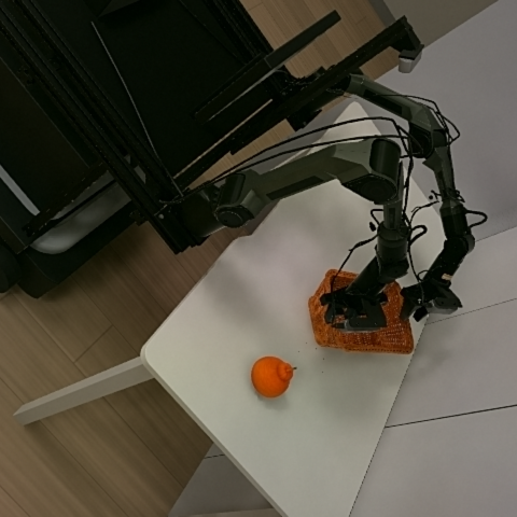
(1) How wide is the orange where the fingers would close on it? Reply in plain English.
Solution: Just about 0.08 m.
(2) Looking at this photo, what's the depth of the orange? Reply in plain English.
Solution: Approximately 1.28 m.
